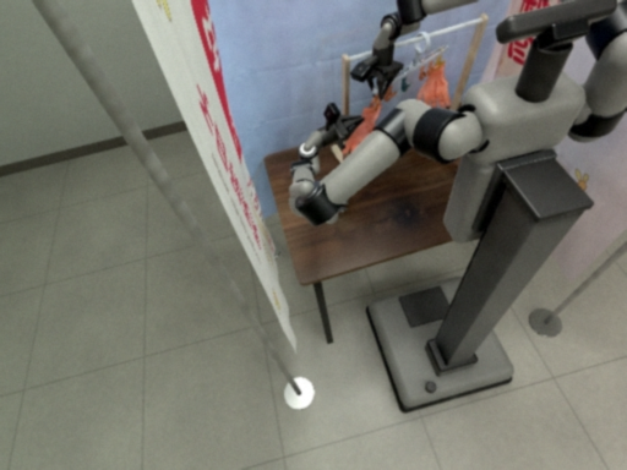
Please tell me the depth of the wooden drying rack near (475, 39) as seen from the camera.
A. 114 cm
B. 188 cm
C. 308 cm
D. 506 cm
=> A
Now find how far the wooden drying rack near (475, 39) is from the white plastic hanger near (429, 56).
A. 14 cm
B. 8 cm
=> A
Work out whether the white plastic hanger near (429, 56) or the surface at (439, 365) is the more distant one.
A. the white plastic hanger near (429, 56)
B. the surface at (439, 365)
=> B
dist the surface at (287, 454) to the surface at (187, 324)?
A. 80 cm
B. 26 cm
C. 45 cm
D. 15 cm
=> A
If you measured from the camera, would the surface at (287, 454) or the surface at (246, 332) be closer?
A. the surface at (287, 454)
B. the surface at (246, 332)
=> A
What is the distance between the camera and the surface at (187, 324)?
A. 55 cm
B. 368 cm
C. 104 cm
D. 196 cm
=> D
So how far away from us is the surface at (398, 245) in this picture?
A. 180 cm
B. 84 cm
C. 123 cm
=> C
